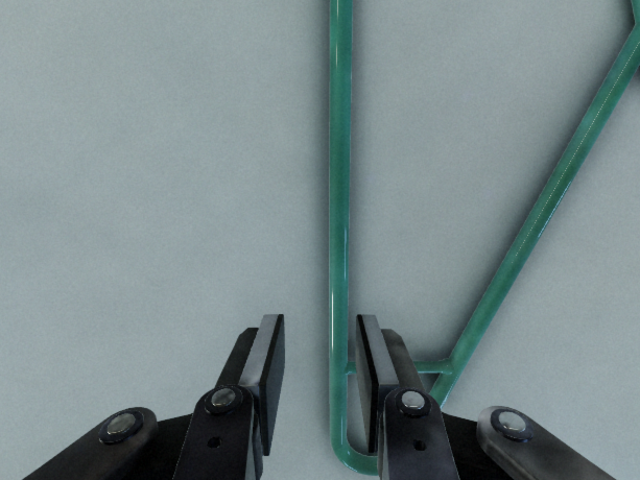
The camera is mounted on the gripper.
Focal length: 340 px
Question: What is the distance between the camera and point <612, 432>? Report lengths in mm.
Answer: 177

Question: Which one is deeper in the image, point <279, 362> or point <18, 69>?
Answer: point <18, 69>

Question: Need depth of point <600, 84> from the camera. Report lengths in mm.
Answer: 137

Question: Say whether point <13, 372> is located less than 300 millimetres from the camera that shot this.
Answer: yes

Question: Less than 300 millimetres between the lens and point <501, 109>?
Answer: yes

